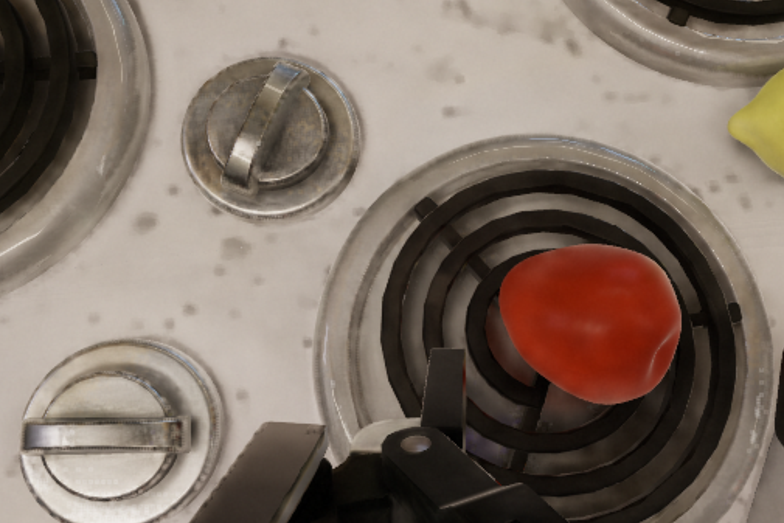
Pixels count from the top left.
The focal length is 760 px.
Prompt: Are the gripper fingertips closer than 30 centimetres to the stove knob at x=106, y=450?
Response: Yep.

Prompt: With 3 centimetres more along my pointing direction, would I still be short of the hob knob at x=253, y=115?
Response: Yep.

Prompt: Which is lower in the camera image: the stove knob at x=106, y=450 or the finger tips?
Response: The stove knob at x=106, y=450.

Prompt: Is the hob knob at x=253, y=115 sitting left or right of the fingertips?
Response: Left.

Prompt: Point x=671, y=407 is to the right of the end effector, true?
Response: Yep.

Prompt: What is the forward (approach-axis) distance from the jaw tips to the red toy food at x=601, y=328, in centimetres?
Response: 0.5 centimetres.

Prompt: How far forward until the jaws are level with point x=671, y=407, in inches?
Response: 1.3 inches.

